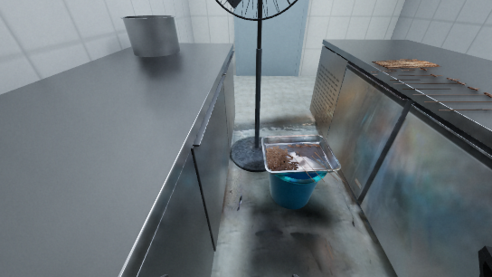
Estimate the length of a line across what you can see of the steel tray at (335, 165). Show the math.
Actual size ≈ 39.5 cm
Opposite edges: (263, 155), (333, 153)
Size in pixels = √((333 − 263)² + (155 − 153)²) = 70 px
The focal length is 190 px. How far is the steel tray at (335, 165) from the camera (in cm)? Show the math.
Depth = focal length × actual size / size in pixels = 190 × 39.5 / 70 = 107.2 cm
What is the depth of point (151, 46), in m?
1.085
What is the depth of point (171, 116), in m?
0.540
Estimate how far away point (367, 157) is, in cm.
100.3
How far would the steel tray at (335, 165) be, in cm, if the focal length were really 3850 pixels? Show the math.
Depth = focal length × actual size / size in pixels = 3850 × 39.5 / 70 = 2172.5 cm
